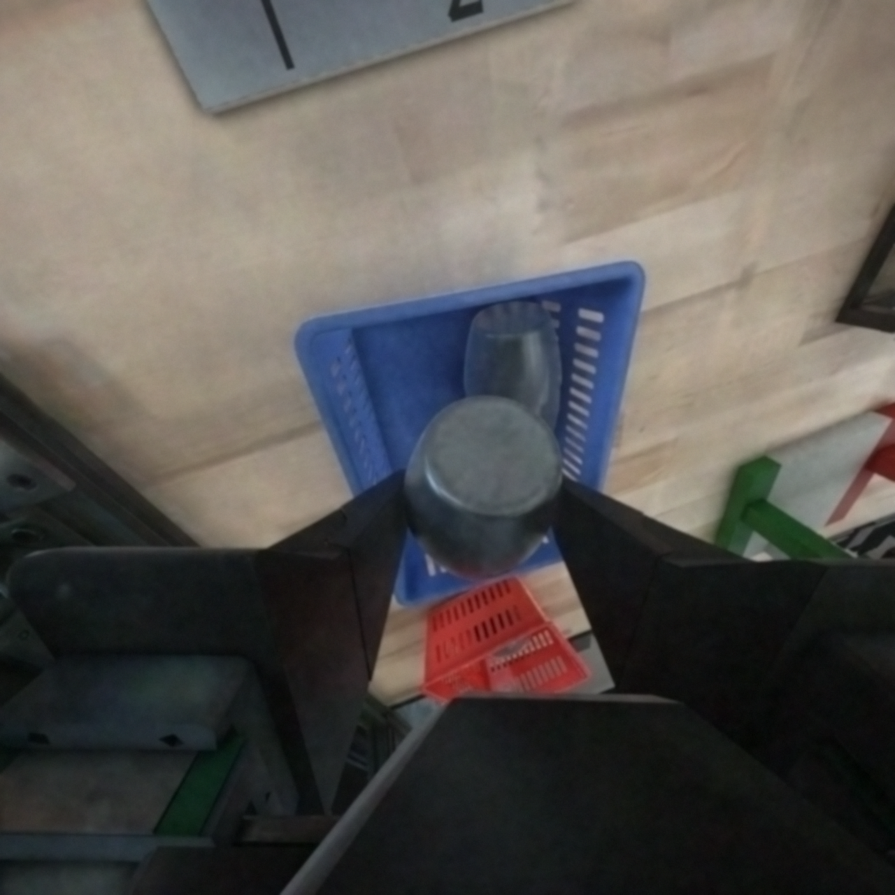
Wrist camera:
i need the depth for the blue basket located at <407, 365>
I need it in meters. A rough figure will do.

About 0.16 metres

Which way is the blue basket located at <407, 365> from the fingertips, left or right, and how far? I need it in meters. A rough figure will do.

Left 0.03 metres

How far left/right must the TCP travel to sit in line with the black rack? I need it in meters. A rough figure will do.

Right 0.25 metres

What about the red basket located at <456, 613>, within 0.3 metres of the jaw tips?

Yes

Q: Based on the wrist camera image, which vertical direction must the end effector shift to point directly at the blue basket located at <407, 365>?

Up

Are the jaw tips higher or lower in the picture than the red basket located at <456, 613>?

Higher

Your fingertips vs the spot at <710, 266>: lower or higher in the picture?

Lower

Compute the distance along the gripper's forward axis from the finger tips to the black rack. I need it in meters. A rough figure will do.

About 0.12 metres

